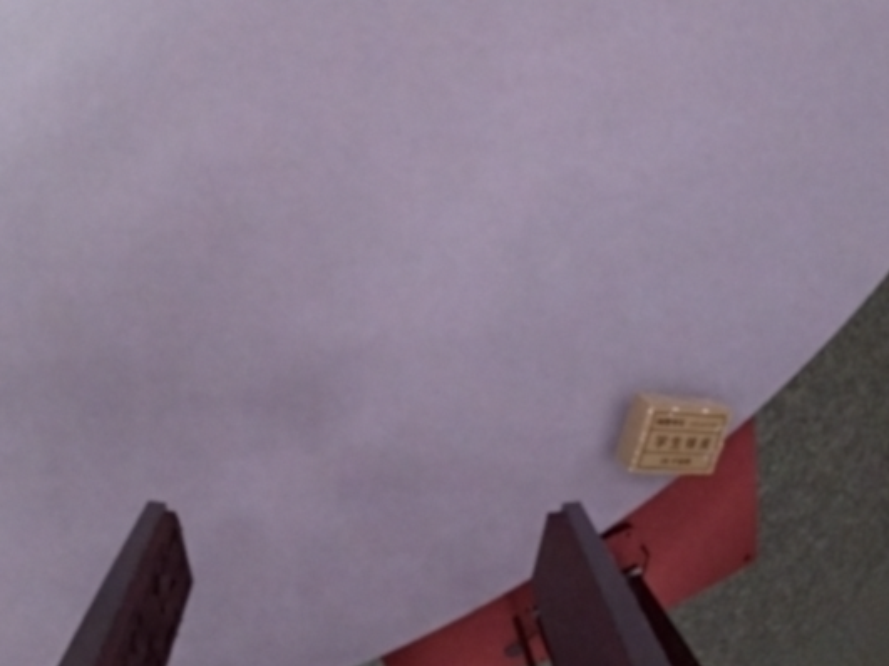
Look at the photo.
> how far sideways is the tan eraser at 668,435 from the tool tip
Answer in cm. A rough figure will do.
9 centimetres to the right
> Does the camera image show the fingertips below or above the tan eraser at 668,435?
below
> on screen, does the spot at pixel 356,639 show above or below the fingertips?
below
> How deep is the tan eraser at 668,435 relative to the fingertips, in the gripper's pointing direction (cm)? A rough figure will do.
5 centimetres
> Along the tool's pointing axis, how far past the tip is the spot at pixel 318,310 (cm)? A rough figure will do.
7 centimetres
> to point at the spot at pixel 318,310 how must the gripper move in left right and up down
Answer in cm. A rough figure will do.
1 centimetre to the left / 2 centimetres up
